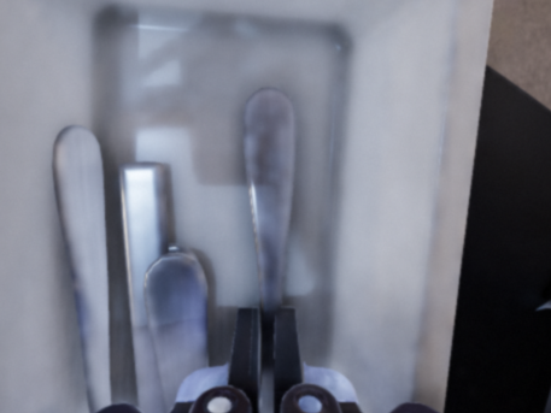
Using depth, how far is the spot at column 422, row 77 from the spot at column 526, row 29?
109.8 cm.
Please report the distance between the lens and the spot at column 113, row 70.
9.3 cm.
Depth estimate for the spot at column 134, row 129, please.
9.7 cm.
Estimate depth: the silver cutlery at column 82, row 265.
8.6 cm.
